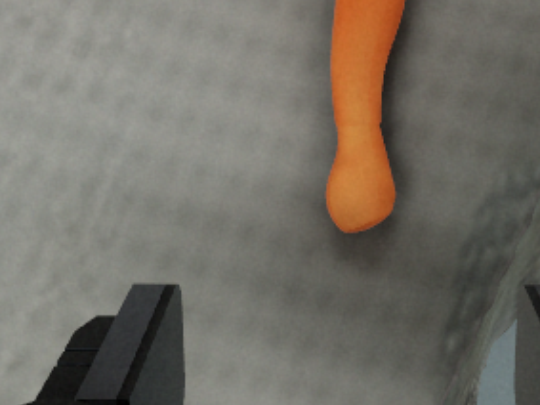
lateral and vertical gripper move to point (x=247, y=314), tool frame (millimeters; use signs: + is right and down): (-24, 37)
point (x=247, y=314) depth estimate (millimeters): 254
